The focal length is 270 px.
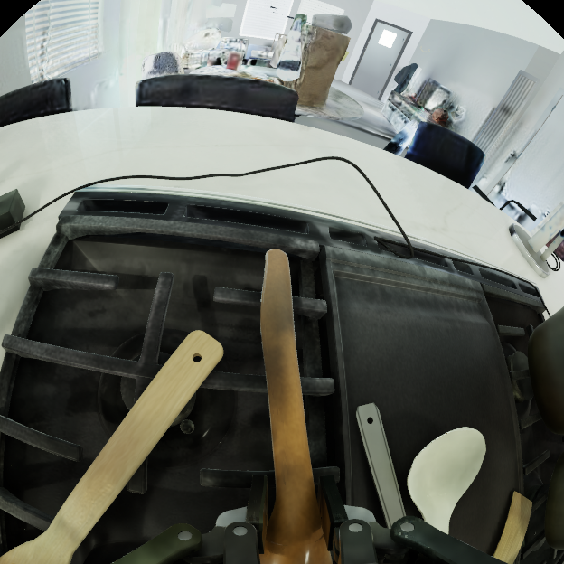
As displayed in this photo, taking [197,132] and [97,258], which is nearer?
[97,258]

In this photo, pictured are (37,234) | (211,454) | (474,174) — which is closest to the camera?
(211,454)

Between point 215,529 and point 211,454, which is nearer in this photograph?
point 215,529

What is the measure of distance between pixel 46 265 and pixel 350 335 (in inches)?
10.77

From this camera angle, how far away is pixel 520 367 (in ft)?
0.901

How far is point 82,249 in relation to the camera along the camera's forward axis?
0.209 m

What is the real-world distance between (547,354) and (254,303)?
1.136 ft

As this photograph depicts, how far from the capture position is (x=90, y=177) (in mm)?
267

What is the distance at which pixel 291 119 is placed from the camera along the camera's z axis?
2.056ft

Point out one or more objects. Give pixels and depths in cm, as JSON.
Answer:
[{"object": "slotted wooden turner", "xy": [139, 419], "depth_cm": 12.2}, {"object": "metallic measuring cup", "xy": [384, 481], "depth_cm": 13.1}, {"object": "white spoon", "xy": [462, 457], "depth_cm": 14.3}, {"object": "black stovetop grate", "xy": [94, 227], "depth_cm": 19.4}, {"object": "dark pot", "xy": [559, 348], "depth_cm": 18.1}]

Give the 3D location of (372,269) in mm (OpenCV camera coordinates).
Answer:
(86, -12, 243)

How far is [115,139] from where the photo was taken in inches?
12.84

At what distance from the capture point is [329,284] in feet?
0.714

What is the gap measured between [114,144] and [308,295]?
0.372 m

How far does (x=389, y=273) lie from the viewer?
0.808 ft

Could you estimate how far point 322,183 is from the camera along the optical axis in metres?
0.354

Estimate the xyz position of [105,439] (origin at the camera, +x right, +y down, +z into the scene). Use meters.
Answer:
(-0.148, 0.128, 0.159)

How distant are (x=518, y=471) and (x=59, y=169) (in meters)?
0.692
